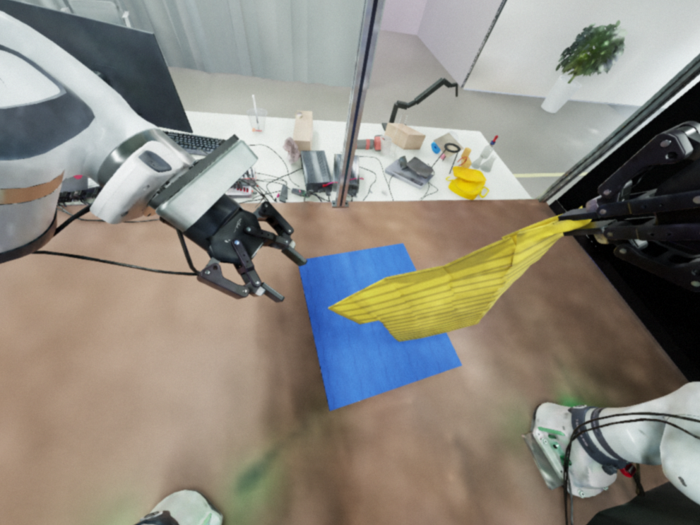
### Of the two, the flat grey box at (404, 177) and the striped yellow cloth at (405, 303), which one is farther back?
flat grey box

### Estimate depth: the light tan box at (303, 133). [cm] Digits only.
121.3

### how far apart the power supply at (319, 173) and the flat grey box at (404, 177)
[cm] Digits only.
46.0

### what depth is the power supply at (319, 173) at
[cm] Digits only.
112.4

